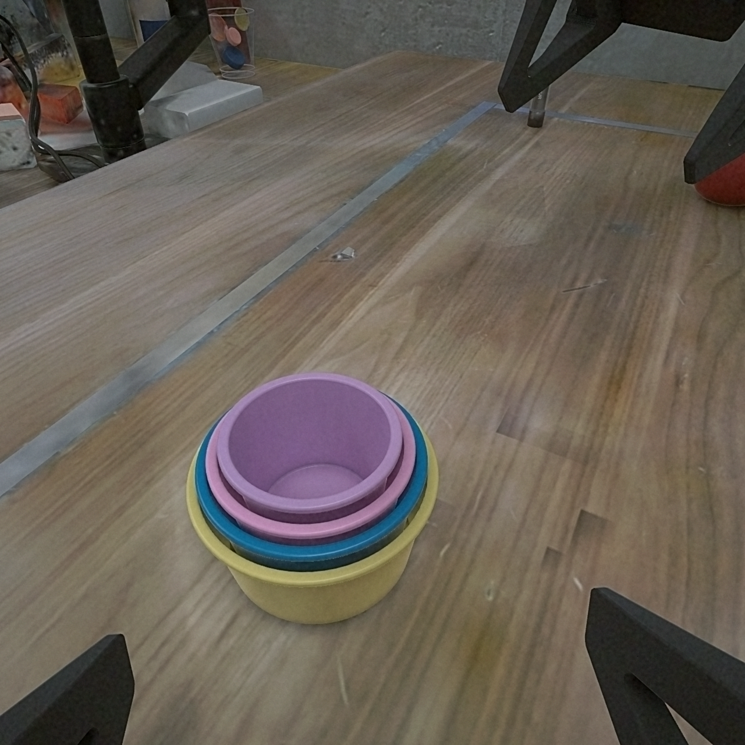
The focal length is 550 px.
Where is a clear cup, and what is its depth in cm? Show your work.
Location: (238, 38)
Edge pixels: (211, 43), (253, 42)
Span in the image = sqrt((253 - 211)^2 + (43 - 42)^2) = 42 px
Physical span ≈ 7.0 cm
Distance from the camera = focal length * physical span / span in the image = 550 * 7.0 / 42 = 91.7 cm
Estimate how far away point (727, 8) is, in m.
0.216
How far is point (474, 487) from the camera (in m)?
0.251
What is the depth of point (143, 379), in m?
0.306
